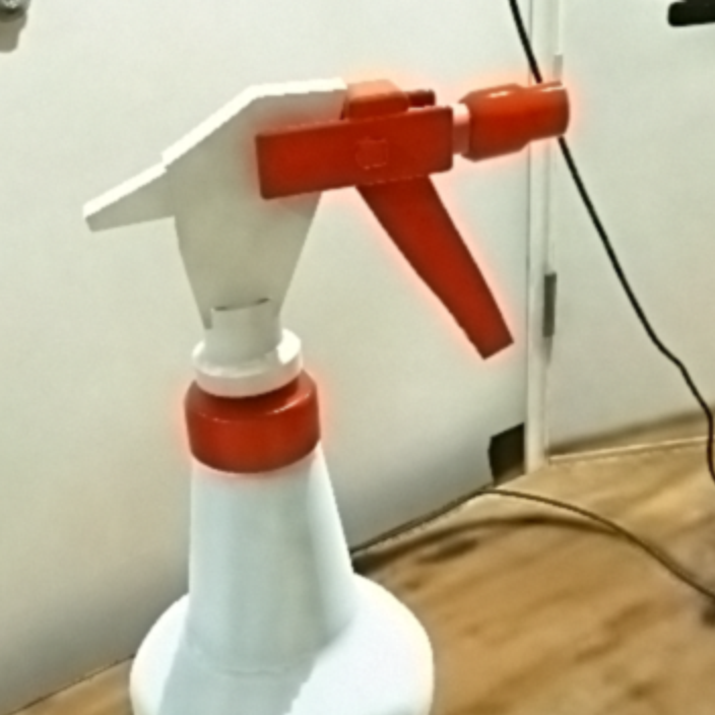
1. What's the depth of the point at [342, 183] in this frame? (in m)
Roughly 0.288 meters.
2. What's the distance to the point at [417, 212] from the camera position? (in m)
Roughly 0.299 meters.
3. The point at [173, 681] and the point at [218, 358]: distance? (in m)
Roughly 0.093 meters.
